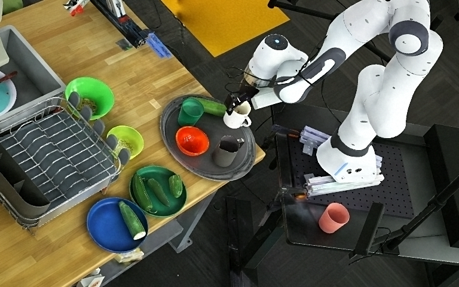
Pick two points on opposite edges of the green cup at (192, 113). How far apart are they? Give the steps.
True size ≈ 7.0 cm
Edges: (180, 110), (200, 116)
Apparent size = √((200 − 180)² + (116 − 110)²) = 21 px
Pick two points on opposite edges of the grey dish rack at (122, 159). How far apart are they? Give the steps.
True size ≈ 33.6 cm
Edges: (24, 109), (80, 202)
Apparent size = √((80 − 24)² + (202 − 109)²) = 109 px
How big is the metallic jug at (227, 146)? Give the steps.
True size ≈ 10.7 cm
Edges: (217, 164), (234, 137)
Apparent size = √((234 − 217)² + (164 − 137)²) = 32 px
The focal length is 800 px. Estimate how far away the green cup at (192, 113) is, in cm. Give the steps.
Depth = focal length × true size ÷ apparent size = 800 × 7.0 ÷ 21 = 266.7 cm
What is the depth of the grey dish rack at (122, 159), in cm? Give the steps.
Depth = focal length × true size ÷ apparent size = 800 × 33.6 ÷ 109 = 246.6 cm
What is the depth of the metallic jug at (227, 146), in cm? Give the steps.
Depth = focal length × true size ÷ apparent size = 800 × 10.7 ÷ 32 = 267.5 cm
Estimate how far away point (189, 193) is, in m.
2.534
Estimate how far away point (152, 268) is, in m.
3.199
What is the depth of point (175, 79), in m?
2.795
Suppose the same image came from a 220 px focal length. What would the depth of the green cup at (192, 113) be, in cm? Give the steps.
Depth = focal length × true size ÷ apparent size = 220 × 7.0 ÷ 21 = 73.3 cm
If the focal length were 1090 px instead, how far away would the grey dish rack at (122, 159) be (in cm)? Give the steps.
Depth = focal length × true size ÷ apparent size = 1090 × 33.6 ÷ 109 = 336.0 cm
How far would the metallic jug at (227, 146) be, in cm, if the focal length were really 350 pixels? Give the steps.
Depth = focal length × true size ÷ apparent size = 350 × 10.7 ÷ 32 = 117.0 cm
